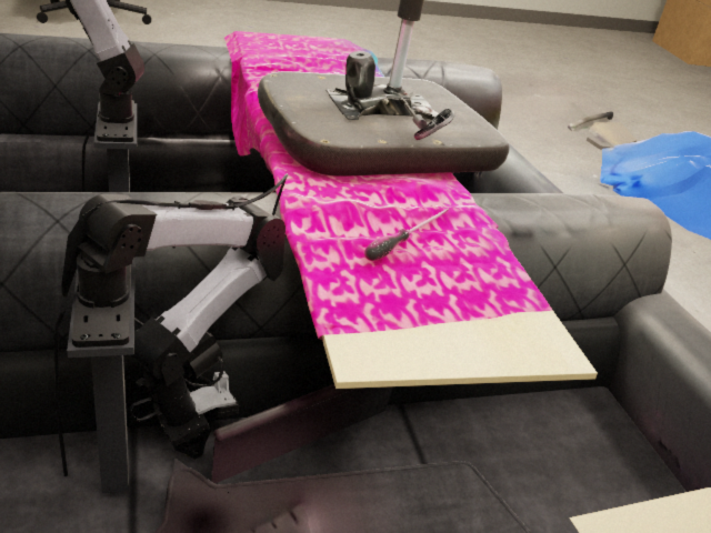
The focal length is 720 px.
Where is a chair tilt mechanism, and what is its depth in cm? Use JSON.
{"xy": [350, 99], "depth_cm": 156.0}
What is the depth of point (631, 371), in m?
1.52
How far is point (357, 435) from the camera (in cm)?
137.3
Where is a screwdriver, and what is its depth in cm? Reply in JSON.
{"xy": [386, 244], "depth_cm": 116.8}
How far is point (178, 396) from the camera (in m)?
1.17
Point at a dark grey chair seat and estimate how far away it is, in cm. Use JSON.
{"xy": [329, 140], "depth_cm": 138.7}
